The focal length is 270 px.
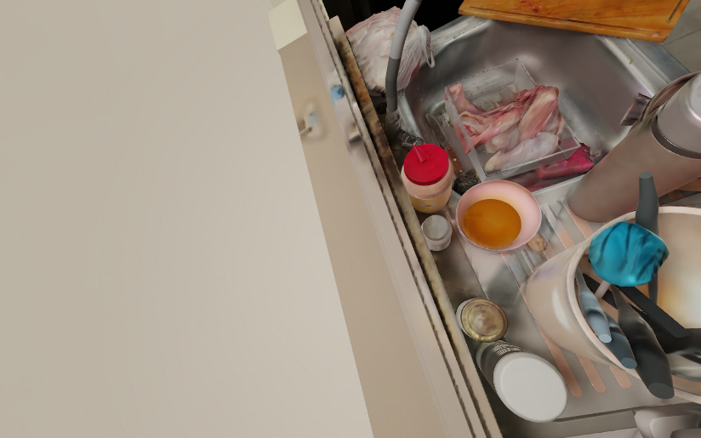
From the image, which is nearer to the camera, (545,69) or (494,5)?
(494,5)

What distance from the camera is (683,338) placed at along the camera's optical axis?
0.991 feet

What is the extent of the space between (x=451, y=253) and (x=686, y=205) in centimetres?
34.2

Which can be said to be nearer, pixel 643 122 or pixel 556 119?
pixel 643 122

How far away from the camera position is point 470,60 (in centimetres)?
74.0

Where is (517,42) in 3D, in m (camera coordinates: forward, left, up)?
(0.721, -0.409, 0.430)

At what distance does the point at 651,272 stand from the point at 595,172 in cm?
18.7

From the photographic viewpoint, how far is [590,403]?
420 mm

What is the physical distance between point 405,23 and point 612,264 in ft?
1.225

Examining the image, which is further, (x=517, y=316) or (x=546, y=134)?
(x=546, y=134)

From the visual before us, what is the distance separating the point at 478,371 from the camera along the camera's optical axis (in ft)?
1.499

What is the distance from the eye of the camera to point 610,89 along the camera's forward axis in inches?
23.28

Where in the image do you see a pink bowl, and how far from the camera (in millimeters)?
[520, 216], 510 millimeters

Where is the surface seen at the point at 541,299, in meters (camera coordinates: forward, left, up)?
(0.396, -0.261, -0.113)

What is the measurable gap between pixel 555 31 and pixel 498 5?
13.9cm

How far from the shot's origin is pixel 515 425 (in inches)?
16.70

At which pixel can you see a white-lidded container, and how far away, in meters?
[542, 399], 0.285 meters

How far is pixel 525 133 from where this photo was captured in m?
0.595

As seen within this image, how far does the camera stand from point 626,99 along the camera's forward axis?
1.856ft

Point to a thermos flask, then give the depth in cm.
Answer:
(619, 180), 37.4 cm
